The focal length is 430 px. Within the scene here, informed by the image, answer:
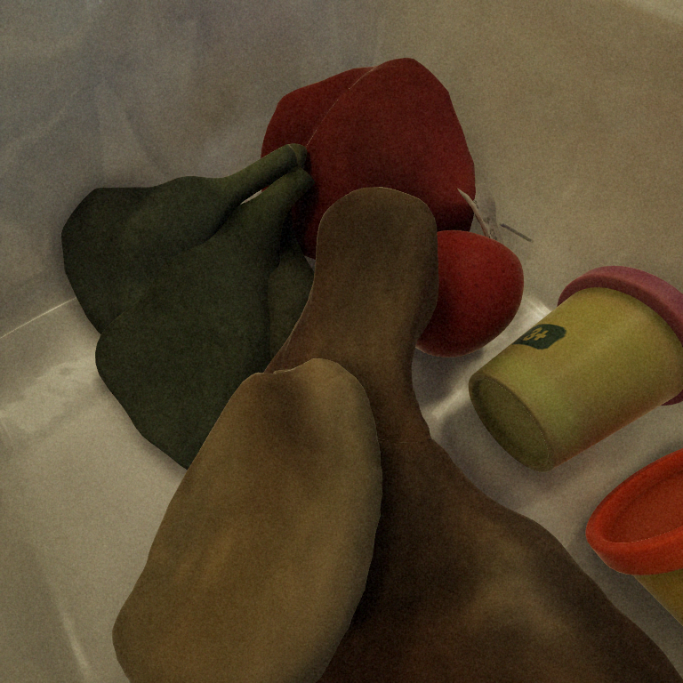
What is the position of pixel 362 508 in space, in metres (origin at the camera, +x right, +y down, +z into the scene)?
(0.003, 0.027, 0.069)

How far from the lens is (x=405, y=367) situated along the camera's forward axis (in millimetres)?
98

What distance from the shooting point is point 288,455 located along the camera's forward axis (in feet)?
0.245

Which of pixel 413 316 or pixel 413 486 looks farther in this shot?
pixel 413 316

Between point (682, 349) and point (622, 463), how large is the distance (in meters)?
0.049

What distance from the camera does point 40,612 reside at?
124 mm

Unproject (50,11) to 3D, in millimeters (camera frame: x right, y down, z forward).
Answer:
(-90, -102, 133)

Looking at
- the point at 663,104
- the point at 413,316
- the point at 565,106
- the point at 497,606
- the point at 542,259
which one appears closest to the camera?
the point at 497,606

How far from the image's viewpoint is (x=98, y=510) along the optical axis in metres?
0.143

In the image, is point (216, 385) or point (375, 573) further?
point (216, 385)

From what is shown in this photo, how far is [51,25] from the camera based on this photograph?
0.442 feet

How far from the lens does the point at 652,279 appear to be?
13.0cm

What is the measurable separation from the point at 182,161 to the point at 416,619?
194mm

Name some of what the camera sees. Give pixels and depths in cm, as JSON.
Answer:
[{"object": "yellow tub", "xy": [560, 369], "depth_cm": 12.6}]

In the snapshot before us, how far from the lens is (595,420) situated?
0.407 feet

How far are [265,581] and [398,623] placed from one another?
30 millimetres

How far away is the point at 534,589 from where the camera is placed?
0.070 metres

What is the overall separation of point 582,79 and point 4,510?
239 millimetres
